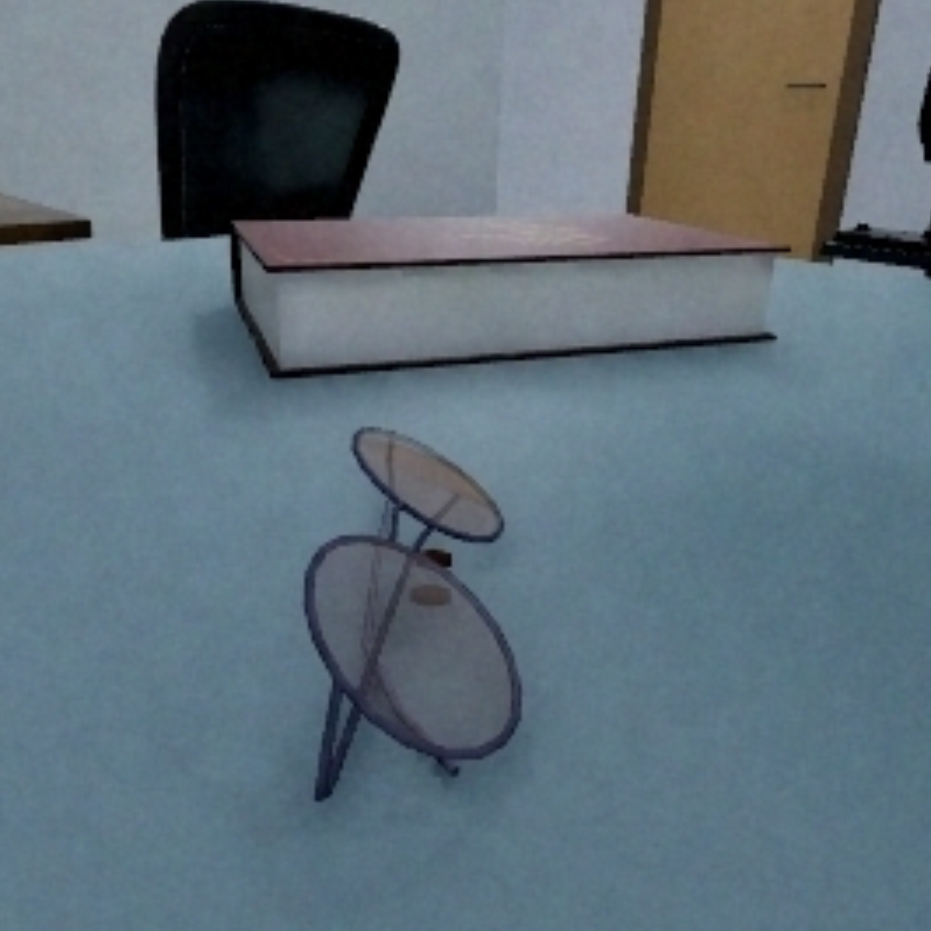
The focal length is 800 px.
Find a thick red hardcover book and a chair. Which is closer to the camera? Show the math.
Thick red hardcover book: pixel (516, 271), depth ≈ 38.1 cm
Chair: pixel (323, 89), depth ≈ 134.6 cm
Depths: 38.1 < 134.6
Closer to the camera: thick red hardcover book
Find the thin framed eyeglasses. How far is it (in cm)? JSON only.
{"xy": [442, 677], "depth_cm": 14.6}
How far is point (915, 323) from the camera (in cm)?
47.9
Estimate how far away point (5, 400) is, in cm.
32.7
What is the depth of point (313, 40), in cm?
126.6
